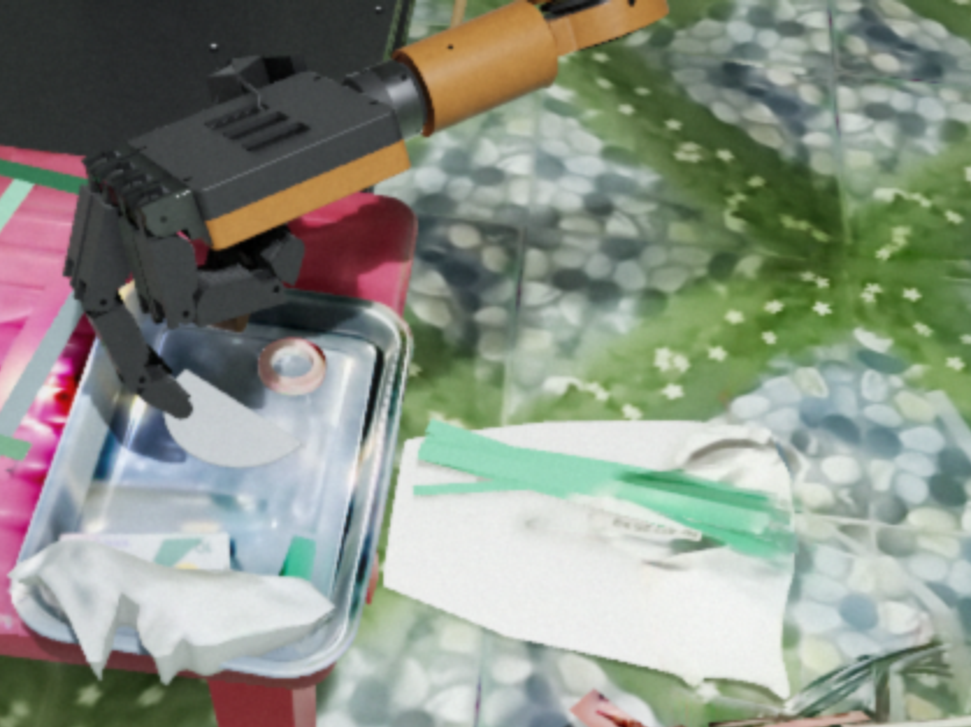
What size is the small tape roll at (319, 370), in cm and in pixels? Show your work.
True span ≈ 4.6 cm
Edge pixels: (257, 365), (326, 365)
Span in the image = 326 - 257 = 69 px
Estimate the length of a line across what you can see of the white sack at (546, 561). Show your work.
True span ≈ 39.6 cm
Edge pixels: (392, 513), (780, 635)
Span in the image = √((780 - 392)² + (635 - 513)²) = 407 px
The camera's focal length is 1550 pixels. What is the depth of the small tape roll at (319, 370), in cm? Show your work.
Distance = focal length · true span / span in the image = 1550 · 4.6 / 69 = 103.3 cm
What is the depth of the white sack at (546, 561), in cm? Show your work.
Distance = focal length · true span / span in the image = 1550 · 39.6 / 407 = 150.8 cm
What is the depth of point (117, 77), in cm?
136.6
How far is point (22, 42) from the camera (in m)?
1.389
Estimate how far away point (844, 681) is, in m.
1.481
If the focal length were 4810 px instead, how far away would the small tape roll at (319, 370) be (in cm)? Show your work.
Distance = focal length · true span / span in the image = 4810 · 4.6 / 69 = 320.7 cm
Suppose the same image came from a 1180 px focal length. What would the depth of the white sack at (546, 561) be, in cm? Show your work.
Distance = focal length · true span / span in the image = 1180 · 39.6 / 407 = 114.8 cm
